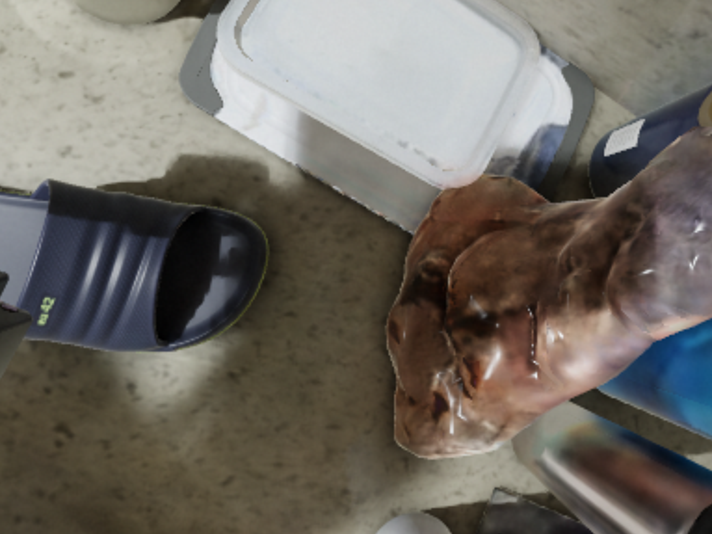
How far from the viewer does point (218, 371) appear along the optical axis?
1.234ft

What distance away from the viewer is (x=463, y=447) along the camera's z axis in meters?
0.34

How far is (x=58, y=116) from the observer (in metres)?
0.36

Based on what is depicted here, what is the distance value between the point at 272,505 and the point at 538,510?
0.22 metres

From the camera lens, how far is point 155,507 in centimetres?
37.3

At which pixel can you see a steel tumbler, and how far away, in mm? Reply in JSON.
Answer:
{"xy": [580, 462], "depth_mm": 297}

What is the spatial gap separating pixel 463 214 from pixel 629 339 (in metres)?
0.14

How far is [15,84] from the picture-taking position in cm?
36.2

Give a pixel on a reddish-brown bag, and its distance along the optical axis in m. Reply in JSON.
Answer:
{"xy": [571, 293], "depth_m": 0.289}

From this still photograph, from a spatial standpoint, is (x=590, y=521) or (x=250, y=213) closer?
(x=590, y=521)

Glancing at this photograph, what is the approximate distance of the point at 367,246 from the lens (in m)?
0.39

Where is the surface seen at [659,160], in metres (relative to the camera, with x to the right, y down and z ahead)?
(0.209, -0.073, 0.300)

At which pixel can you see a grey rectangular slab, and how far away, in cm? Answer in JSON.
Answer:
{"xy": [408, 207], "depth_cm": 38.0}

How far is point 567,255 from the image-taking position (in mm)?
298

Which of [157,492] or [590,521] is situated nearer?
[590,521]

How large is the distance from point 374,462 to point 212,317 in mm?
170

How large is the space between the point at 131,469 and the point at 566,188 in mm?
407

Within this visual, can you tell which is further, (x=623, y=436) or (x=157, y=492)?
(x=157, y=492)

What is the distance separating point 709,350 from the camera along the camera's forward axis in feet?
0.86

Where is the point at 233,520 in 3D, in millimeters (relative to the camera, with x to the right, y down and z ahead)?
(-86, 186, 378)

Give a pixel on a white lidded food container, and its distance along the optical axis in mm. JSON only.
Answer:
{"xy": [361, 34], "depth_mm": 373}
